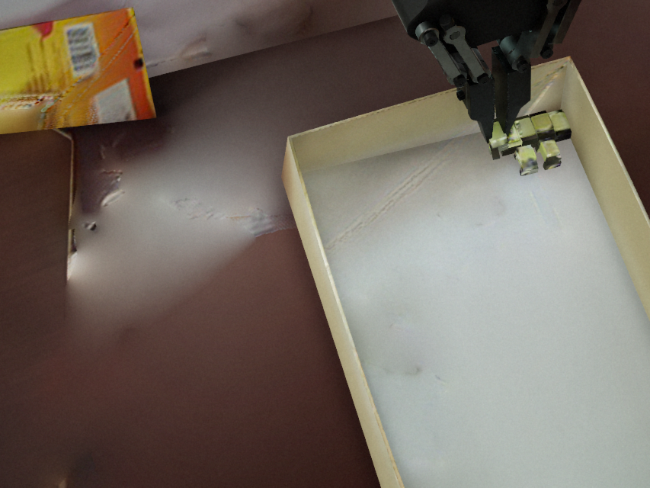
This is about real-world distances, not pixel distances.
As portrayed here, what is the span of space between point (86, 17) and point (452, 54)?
19.9 cm

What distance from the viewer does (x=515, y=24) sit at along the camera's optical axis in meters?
0.664

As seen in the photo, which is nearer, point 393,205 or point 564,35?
point 564,35

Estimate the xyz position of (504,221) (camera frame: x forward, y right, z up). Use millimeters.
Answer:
(758, 98, 12)

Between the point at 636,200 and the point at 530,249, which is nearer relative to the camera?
the point at 636,200

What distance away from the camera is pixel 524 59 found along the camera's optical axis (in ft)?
2.254

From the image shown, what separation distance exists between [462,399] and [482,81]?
162mm

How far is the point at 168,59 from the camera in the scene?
2.684 feet

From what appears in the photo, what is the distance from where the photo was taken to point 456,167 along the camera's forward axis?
0.775 meters

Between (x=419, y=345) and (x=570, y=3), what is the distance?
19.3 cm

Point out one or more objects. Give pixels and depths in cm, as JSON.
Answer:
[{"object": "electronic component", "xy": [498, 139], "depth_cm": 73.9}]

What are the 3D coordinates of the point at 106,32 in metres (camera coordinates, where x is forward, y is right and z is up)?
(0.750, -0.118, 0.114)

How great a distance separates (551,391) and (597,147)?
134mm

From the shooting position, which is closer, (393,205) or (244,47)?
(393,205)

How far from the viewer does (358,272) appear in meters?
0.748

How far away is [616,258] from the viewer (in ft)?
2.438

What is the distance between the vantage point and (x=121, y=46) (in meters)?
0.760

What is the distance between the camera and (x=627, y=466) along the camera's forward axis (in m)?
0.689
